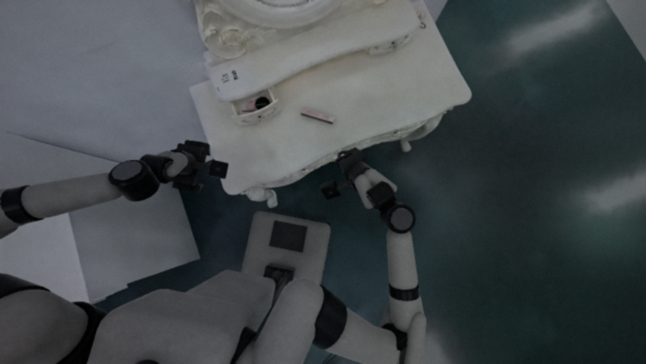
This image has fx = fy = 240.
In this image, is point (436, 302) over 71 cm away from the camera?
A: Yes
B: No
Answer:
A
280 cm — is point (557, 244) closer than that to the camera?
A: No
B: Yes
Answer:
B
Estimate how far from the lens point (355, 172) is.
A: 58 cm
B: 122 cm
Answer:
A
Point (491, 195) — depth?
A: 159 cm
B: 349 cm
Answer:
A
